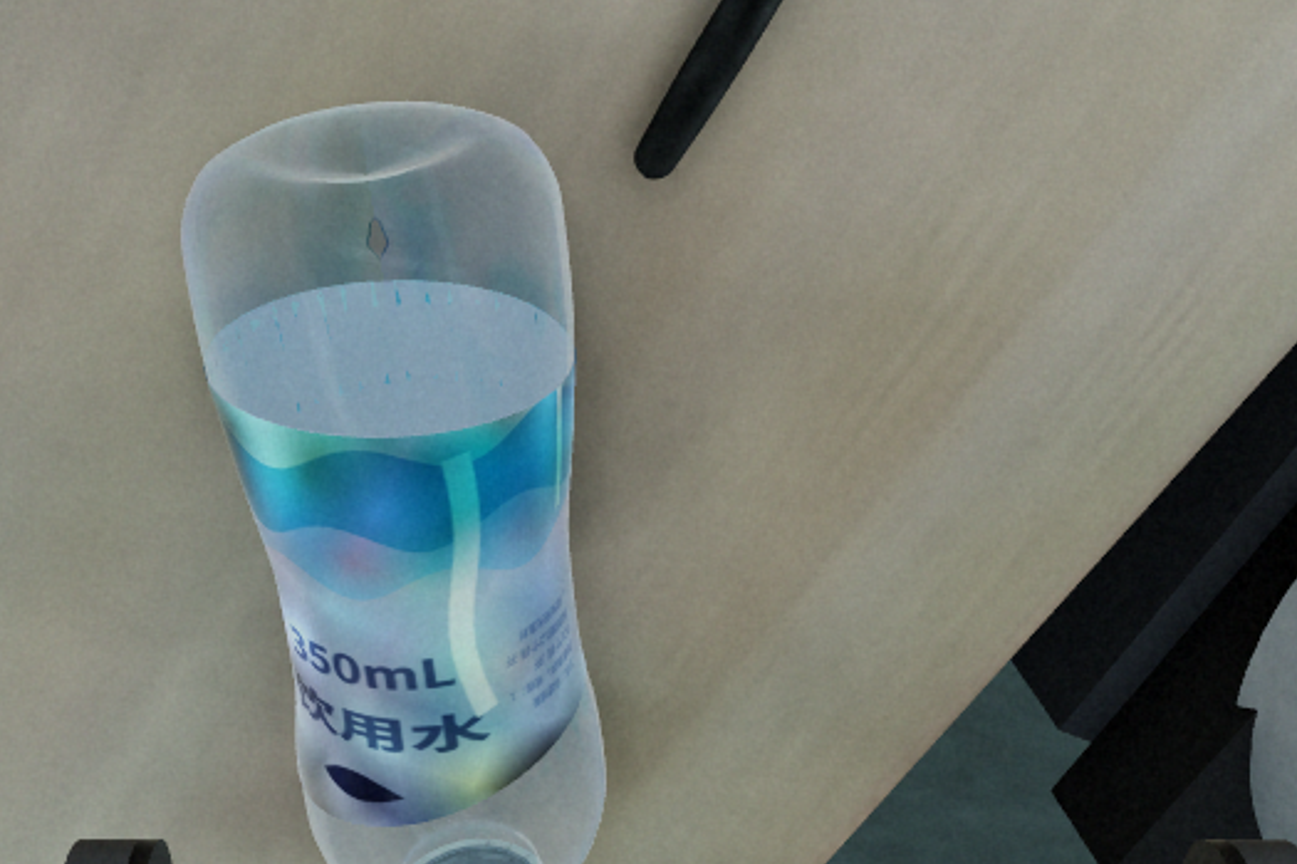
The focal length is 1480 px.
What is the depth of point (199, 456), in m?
0.27
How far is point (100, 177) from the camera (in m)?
0.24
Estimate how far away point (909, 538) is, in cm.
29.5
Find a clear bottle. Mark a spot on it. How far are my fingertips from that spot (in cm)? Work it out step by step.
Where the fingertips would meet: at (668, 850), depth ~ 13.2 cm
Clear bottle: at (429, 424), depth ~ 20.4 cm
Ahead = object depth - fingertip depth = 20.4 - 13.2 = 7.2 cm
Right of the fingertips ~ -2.6 cm
Down from the fingertips ~ -4.2 cm
Distance = sqrt(ahead**2 + right**2 + down**2) = sqrt(7.2**2 + (-2.6)**2 + (-4.2)**2) = 8.7 cm
